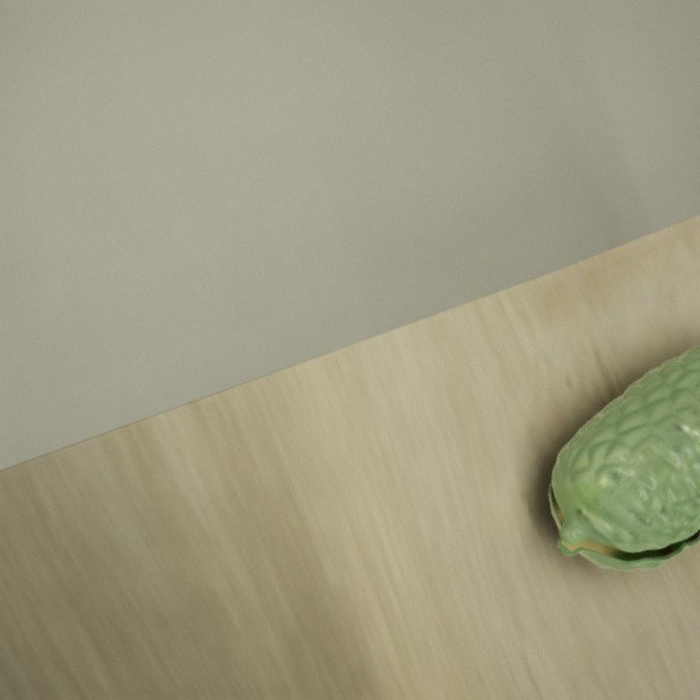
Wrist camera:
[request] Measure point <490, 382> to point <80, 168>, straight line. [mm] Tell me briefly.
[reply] About 830 mm.
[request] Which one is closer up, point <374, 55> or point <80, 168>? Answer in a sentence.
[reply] Point <80, 168> sits closer.
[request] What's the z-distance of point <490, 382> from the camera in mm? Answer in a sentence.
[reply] That's 238 mm.
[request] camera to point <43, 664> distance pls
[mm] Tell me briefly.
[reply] Close to 188 mm.
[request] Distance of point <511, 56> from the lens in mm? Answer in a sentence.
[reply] Its depth is about 1192 mm.
